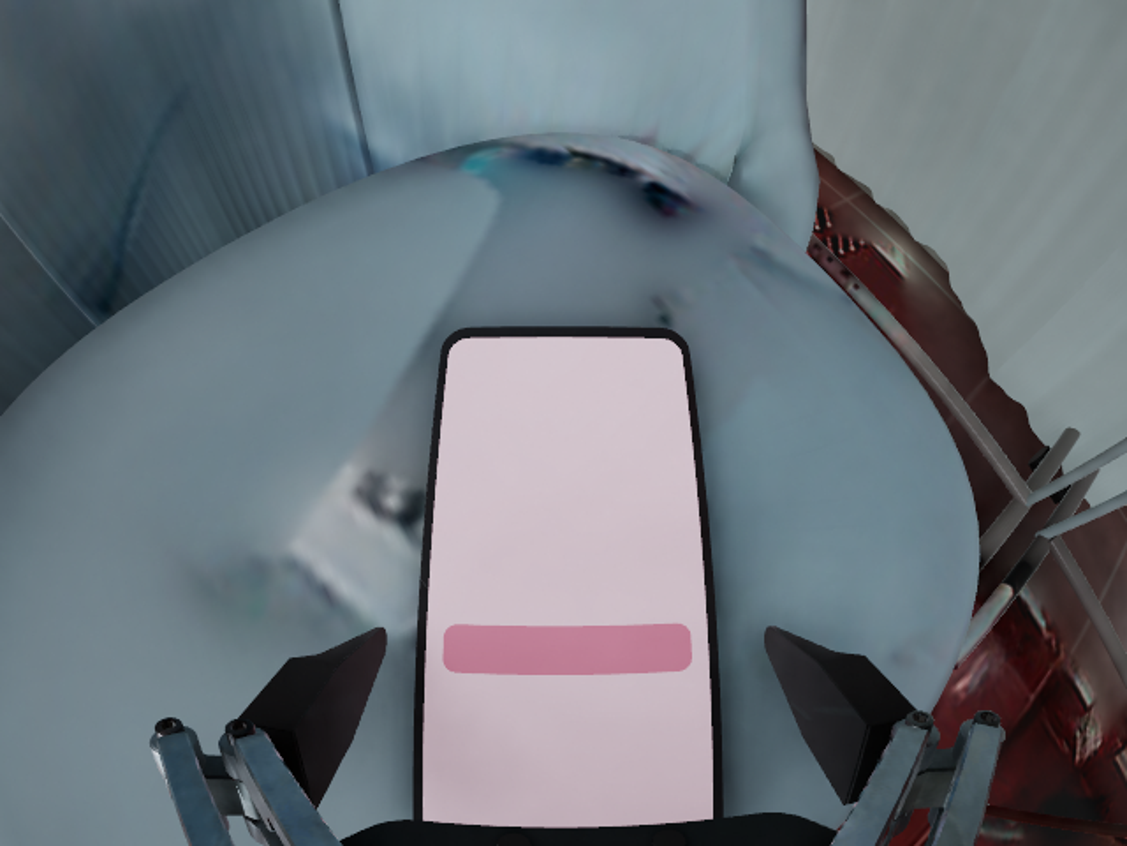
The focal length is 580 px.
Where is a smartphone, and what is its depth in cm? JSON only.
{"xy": [615, 721], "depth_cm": 14.4}
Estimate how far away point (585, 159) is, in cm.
25.8
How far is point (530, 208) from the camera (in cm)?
23.9
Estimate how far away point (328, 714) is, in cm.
10.0
